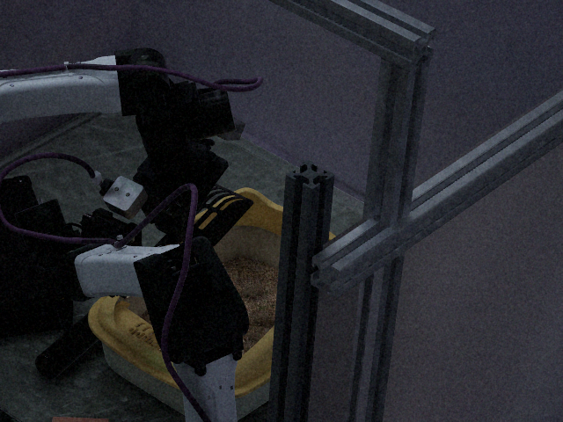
Between the surface at (121, 52) and the surface at (217, 17), how much farther out is the latter? Use m. Digits only.
0.7
Say the depth of the black slotted litter scoop at pixel (223, 218). Use m. Digits only.
2.9
From the camera, how far is the black microphone at pixel (66, 346)? Use m. Digits only.
3.0
Distance between the surface at (121, 52) and the black microphone at pixel (66, 346) please
Use m. Digits only.
0.5
Relative to the camera, is the surface at (81, 389) nearer than the surface at (411, 140)? (Y/N)
N
I want to know how far the surface at (24, 168) is from the camera. Use m. Digits only.
3.4
